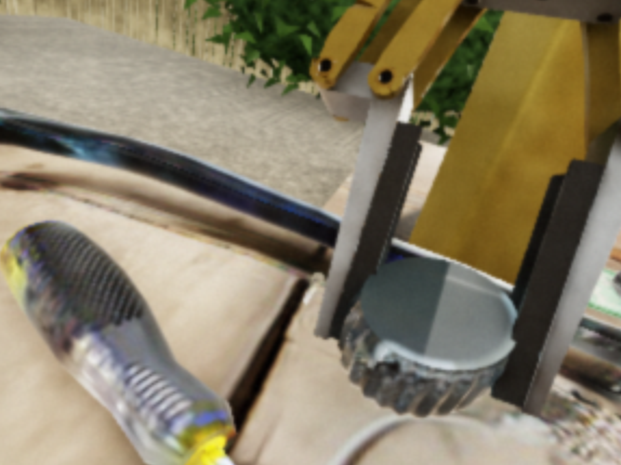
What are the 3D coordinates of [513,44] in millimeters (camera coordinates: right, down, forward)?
(269, -241, 601)

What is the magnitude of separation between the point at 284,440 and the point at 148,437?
0.150 ft

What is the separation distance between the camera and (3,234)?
0.200 meters

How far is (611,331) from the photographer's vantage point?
18.4 cm

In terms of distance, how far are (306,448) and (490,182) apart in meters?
0.551

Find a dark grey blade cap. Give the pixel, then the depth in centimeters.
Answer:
(416, 344), 10.7 centimeters

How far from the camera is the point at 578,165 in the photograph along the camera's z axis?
0.115 m

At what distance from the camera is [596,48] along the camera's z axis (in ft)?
0.455

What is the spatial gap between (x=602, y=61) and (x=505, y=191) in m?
0.507

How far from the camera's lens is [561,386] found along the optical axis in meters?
0.186

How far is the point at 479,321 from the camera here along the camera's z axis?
0.383ft

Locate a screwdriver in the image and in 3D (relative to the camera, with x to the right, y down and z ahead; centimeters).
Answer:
[115,334], at (-6.0, 3.3, 12.7)

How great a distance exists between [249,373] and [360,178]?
81mm

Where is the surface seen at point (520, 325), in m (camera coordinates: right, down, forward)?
(0.056, 0.027, 0.113)

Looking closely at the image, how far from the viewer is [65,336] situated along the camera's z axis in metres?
0.127

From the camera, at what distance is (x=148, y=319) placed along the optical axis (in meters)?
0.138
